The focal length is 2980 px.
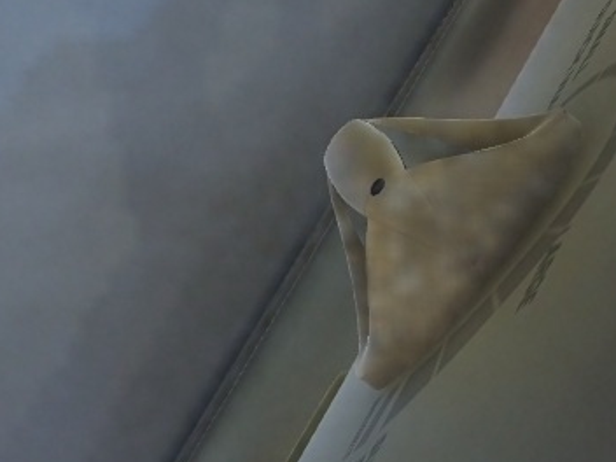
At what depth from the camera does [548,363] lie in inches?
10.93

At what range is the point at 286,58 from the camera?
0.514 m

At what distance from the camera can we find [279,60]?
51.4cm

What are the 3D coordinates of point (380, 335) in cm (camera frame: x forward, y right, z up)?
(32.5, 0.8, -1.1)

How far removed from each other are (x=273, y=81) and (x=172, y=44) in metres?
0.020

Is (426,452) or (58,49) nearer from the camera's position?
(426,452)

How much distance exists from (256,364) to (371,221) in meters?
0.141

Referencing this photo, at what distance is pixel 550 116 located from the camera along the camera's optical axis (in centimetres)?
33.6

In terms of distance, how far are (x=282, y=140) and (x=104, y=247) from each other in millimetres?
39

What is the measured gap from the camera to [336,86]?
510 millimetres

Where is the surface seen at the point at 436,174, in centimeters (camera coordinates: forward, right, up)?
(32.1, 1.4, 0.6)

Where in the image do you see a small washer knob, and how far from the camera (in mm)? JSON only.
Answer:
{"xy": [429, 210], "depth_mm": 319}

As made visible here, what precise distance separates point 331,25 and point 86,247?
0.069 meters

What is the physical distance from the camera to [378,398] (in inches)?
12.99

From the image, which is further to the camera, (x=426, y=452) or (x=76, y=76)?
(x=76, y=76)

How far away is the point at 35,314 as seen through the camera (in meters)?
0.468

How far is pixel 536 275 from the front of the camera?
302mm
